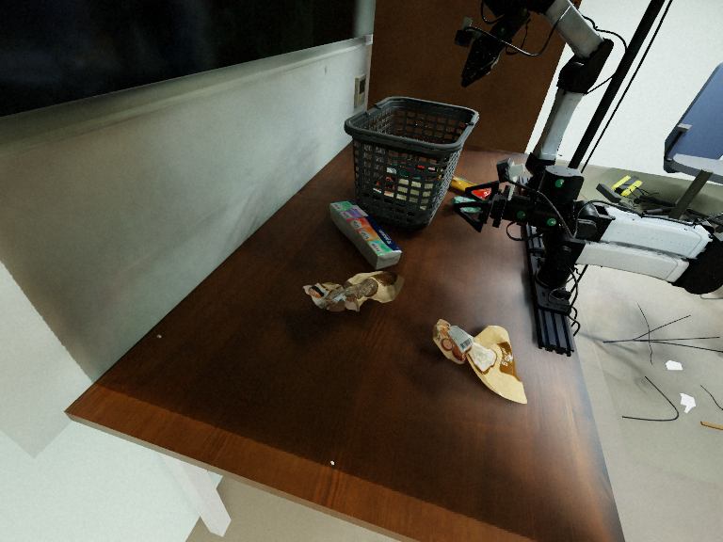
1. Find the distance between the spot at pixel (70, 228) and the tissue pack at pixel (375, 252).
Estimated: 56 cm.
2. Give me the range from the camera to the tissue pack at pixel (375, 252).
83 cm.
3. So how far away from us is the grey plastic basket at pixel (452, 151) in this picture?
80 cm.
4. does the spot at pixel (70, 228) exceed 30 cm in distance from the camera
(Y/N)
Y
5. Tell me how far into the scene the spot at pixel (50, 108) sits, measured from the camera.
It's roughly 44 cm from the lens.
6. hey which is further back, the spot at pixel (27, 256) or the spot at pixel (371, 382)
The more distant is the spot at pixel (371, 382).
